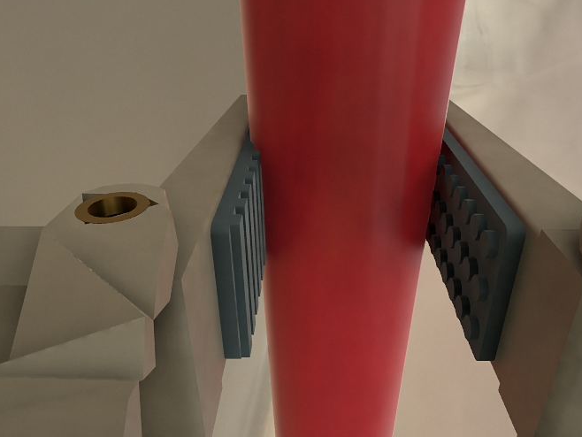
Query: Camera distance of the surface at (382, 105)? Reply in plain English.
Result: Depth: 6.1 cm.
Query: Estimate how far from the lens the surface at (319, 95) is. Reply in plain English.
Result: The depth is 6.0 cm.
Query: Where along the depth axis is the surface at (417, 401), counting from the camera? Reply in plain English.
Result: It's about 21.1 cm away.
